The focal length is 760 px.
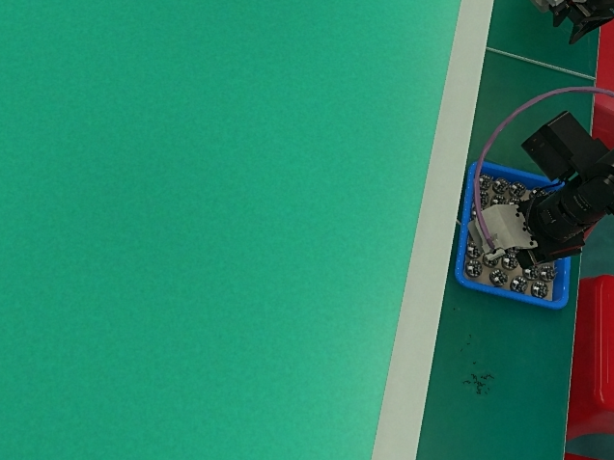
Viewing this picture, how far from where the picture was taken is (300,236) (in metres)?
0.575

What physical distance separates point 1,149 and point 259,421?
0.279m

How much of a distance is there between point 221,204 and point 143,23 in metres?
0.179

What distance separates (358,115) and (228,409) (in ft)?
0.846

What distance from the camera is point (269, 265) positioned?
56.3 cm

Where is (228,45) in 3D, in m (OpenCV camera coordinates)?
(-0.066, -0.155, 0.634)

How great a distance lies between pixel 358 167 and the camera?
23.80 inches

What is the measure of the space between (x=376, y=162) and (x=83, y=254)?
0.774 ft

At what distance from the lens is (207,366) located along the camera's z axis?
529 mm

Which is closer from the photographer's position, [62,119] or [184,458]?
[184,458]

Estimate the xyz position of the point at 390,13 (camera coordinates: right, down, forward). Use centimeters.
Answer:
(7.5, -19.3, 66.9)

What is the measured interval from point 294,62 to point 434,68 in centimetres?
12.2

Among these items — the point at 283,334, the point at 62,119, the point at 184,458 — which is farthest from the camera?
the point at 62,119

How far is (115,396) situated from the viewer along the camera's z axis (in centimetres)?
51.4

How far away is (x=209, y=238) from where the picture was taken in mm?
565

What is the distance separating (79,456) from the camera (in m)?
0.497

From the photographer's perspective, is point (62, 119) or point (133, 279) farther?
point (62, 119)

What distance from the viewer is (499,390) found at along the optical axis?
3.634 ft

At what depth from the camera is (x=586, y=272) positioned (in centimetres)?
201.9

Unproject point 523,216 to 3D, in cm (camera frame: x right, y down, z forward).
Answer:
(27.5, -1.7, 96.0)

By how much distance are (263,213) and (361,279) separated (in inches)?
3.52

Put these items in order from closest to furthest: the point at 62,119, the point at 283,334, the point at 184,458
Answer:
1. the point at 184,458
2. the point at 283,334
3. the point at 62,119
